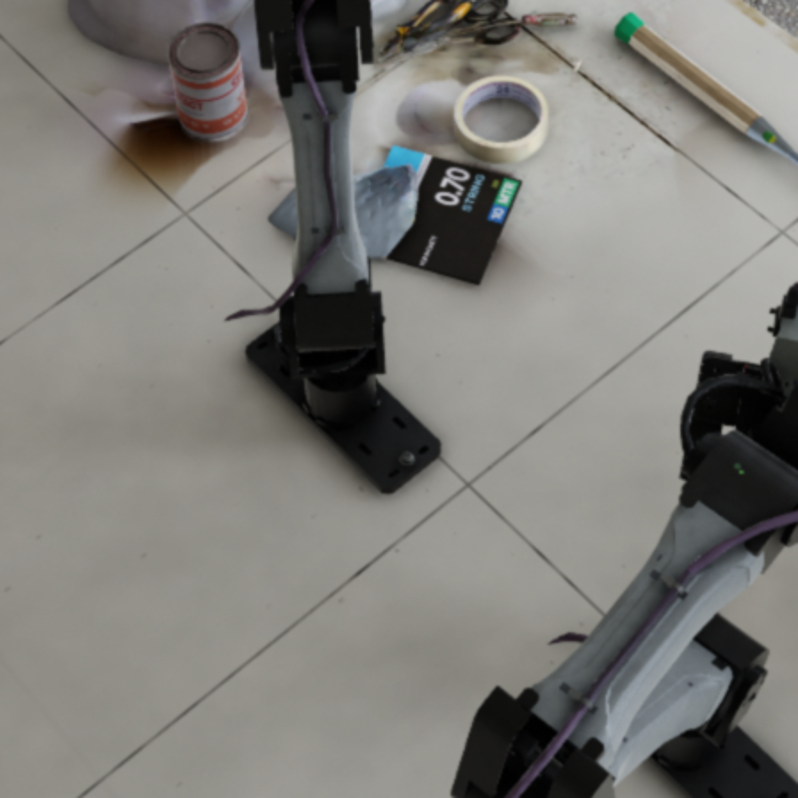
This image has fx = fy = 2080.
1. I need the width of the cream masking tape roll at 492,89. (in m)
About 0.09m, judging by the image.
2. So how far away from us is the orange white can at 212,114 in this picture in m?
Roughly 2.02m from the viewpoint.
